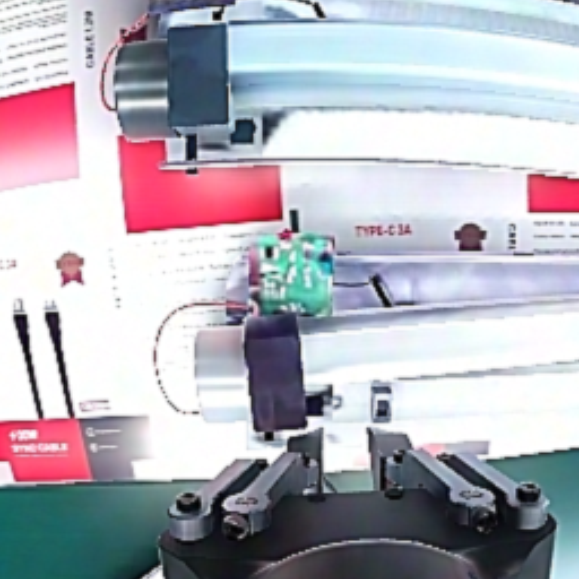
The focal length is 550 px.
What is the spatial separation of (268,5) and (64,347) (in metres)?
0.227

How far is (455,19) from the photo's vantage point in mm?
267

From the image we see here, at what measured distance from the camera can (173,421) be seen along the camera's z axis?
0.327 meters

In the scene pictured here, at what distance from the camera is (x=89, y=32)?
0.281m

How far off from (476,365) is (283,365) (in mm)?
95

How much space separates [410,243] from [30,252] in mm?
221

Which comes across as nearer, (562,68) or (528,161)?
(562,68)

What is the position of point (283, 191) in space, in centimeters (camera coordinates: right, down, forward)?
(-0.3, -5.4, 30.1)

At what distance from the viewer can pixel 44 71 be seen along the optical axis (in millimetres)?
284

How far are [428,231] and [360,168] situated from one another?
0.172 ft

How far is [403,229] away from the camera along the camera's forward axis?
306 millimetres

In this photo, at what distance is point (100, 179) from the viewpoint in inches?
11.72

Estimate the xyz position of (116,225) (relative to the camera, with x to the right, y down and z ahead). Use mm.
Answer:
(-98, -38, 303)

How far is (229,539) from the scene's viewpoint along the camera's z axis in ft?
0.363

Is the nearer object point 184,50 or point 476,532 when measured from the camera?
point 476,532

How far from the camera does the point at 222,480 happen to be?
132 millimetres

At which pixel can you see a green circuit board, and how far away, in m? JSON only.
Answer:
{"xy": [274, 281], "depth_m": 0.271}

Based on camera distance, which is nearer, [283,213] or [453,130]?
[453,130]
